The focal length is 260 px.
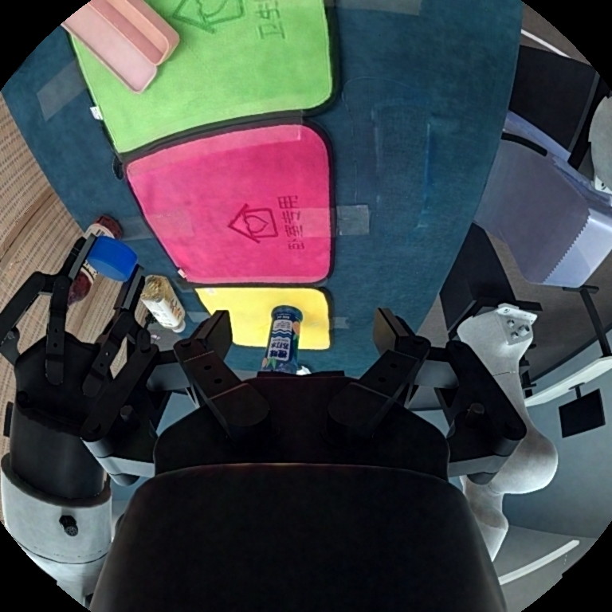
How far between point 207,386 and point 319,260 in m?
0.36

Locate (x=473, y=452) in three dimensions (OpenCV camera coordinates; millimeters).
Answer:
(49, 43, 56)

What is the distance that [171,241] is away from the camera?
1.286 ft

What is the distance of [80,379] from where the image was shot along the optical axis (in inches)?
4.62

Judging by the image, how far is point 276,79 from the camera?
186 mm

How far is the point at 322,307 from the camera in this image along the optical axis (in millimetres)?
533

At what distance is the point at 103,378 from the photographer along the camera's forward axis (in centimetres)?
12.9

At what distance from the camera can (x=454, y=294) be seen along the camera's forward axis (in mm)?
559

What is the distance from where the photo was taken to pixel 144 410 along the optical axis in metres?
0.08

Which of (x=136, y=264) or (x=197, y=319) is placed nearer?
(x=136, y=264)

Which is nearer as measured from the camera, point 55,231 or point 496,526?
point 496,526

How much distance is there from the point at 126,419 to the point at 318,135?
0.957 feet

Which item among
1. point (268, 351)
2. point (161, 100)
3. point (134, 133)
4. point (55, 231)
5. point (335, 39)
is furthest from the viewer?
point (55, 231)

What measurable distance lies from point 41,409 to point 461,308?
67.7 centimetres

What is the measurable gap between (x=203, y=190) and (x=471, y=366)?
352 millimetres

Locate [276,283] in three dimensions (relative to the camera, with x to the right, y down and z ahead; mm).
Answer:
(-55, -42, 473)

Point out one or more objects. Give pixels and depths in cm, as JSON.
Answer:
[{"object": "pink case", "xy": [142, 70], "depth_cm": 15.2}, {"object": "pink cloth", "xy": [253, 218], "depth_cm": 34.8}, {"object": "blue drink bottle", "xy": [290, 319], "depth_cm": 52.1}]

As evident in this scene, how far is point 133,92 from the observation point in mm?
172
